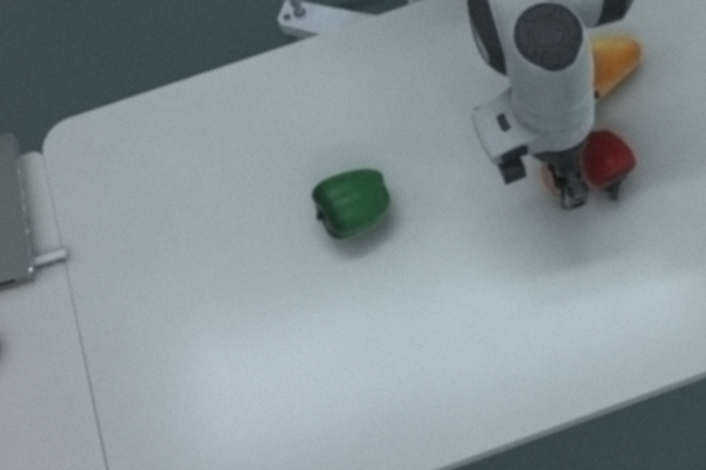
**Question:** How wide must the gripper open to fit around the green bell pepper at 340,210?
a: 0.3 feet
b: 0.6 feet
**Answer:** a

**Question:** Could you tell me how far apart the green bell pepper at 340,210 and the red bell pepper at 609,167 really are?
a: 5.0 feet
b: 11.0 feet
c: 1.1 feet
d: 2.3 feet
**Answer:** c

